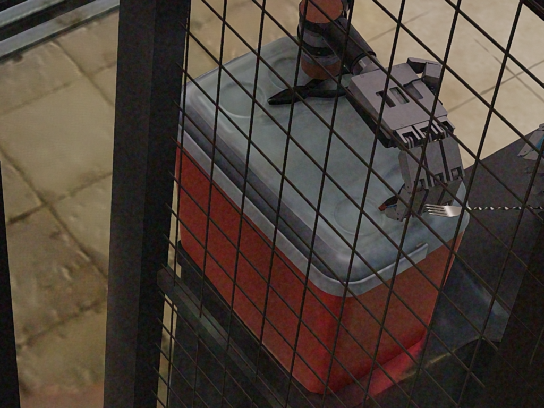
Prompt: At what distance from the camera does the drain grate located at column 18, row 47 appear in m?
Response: 3.80 m.

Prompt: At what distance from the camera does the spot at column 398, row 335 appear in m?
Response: 2.49 m.

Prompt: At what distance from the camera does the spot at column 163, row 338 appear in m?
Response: 3.31 m.

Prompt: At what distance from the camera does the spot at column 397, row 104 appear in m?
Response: 2.19 m.

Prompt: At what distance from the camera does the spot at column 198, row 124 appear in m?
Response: 2.36 m.

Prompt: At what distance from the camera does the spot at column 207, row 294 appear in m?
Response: 2.68 m.

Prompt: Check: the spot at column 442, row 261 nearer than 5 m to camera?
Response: Yes.

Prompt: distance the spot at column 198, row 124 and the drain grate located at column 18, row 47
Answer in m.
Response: 1.55 m.

